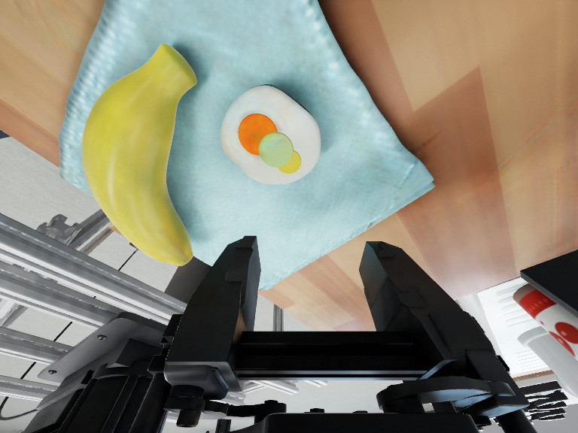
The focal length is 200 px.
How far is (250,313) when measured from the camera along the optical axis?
7.2 cm

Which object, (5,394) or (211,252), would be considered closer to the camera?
(211,252)

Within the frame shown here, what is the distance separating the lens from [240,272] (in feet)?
0.221

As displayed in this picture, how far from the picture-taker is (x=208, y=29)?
70 mm

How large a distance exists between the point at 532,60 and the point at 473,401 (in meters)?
0.138

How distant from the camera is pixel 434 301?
0.197ft

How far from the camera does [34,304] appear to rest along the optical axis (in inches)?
7.39

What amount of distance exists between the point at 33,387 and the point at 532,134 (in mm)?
727

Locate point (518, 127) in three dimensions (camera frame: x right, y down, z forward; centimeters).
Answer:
(12.2, -4.8, 10.5)

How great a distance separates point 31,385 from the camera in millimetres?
346

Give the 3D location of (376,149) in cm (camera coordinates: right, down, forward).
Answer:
(4.4, -3.3, 9.7)

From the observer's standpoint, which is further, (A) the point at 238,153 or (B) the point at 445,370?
(A) the point at 238,153

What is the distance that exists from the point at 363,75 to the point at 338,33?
0.77 inches

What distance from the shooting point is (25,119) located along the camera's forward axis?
9.6 cm

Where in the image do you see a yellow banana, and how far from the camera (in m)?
(139, 154), 0.074 m

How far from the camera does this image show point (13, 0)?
73 mm

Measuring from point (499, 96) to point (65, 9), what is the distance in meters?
0.191

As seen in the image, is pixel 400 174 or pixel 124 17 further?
pixel 400 174
